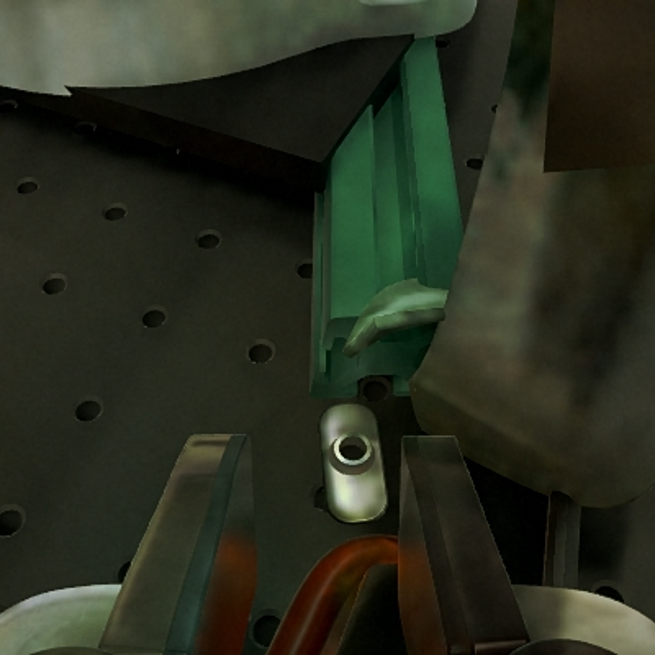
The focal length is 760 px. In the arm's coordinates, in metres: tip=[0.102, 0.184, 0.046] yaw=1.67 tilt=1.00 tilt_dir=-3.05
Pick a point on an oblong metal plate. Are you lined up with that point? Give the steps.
Oblong metal plate: at (359, 505)
Spot straight below the gripper: (324, 592)
Gap right in the picture ≈ 0.007 m
Gap up in the picture ≈ 0.017 m
Picture right, in the arm's axes = (cos(yaw), sin(yaw)) = (cos(1.67), sin(1.67)) = (-0.099, 0.995)
Picture up, in the arm's axes = (-sin(yaw), cos(yaw)) = (-0.995, -0.099)
Move = gap right × picture right + gap up × picture up = 0.007 × (-0.099, 0.995) + 0.017 × (-0.995, -0.099) = (-0.018, 0.005) m
New position = tip + move = (0.102, 0.184) + (-0.018, 0.005) = (0.084, 0.189) m
Length of the move = √((-0.018)² + 0.005²) = 0.019 m
Lined up (within 0.02 m)? 0.019 < 0.02, so yes
